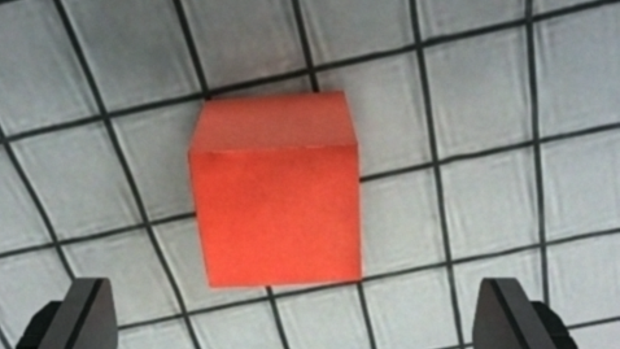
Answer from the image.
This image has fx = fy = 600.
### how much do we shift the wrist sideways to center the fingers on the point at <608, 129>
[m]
0.118 metres right

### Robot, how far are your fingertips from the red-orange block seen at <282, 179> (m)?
0.042 metres

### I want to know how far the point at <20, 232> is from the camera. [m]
0.240 metres

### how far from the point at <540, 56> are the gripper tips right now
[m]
0.129 metres

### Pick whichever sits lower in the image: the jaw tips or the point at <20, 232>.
the jaw tips

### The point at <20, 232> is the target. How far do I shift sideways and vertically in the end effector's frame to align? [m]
0.109 metres left, 0.037 metres down

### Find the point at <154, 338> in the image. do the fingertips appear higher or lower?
higher

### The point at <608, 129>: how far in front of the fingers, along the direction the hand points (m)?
0.088 metres

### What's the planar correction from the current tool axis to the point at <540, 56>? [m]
0.087 metres right, 0.034 metres up

